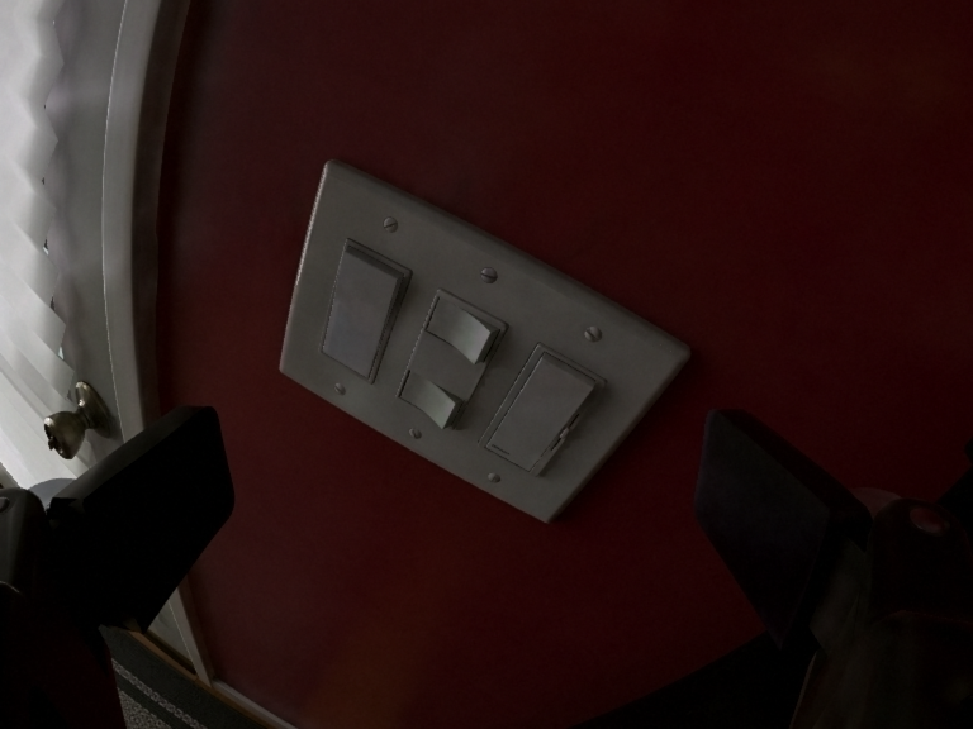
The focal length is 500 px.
**Question:** Lateral offset direction of the light switch plate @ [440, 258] relative to the TCP: left or right? Tell me briefly.
**Answer:** Easy: left.

**Question:** Lateral offset direction of the light switch @ [360, 274] relative to the TCP: left or right? Tell me briefly.
**Answer:** Easy: left.

**Question:** Lateral offset direction of pixel [421, 342] relative to the TCP: left or right? Tell me briefly.
**Answer:** Easy: left.

**Question:** Lateral offset direction of pixel [787, 682] relative to the TCP: left or right? Tell me briefly.
**Answer:** Easy: right.

**Question:** Lateral offset direction of pixel [349, 1] relative to the TCP: left or right? Tell me briefly.
**Answer:** Easy: left.

**Question:** Need depth of the light switch plate from the camera. Answer in a sentence.
**Answer:** I'd estimate 0.197 metres.

